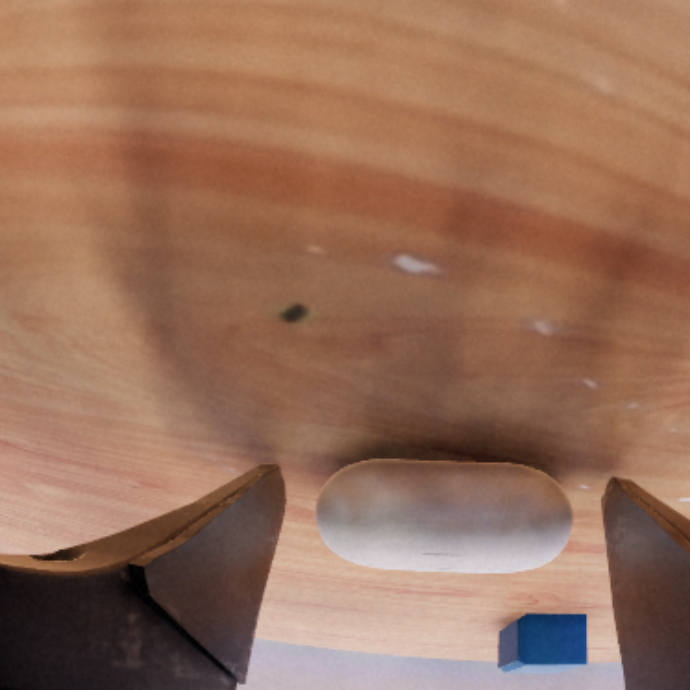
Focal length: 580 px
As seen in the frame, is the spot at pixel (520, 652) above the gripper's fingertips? no
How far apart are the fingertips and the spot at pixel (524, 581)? 0.14 m
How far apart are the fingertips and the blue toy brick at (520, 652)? 0.23 m
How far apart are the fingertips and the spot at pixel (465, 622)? 0.26 m
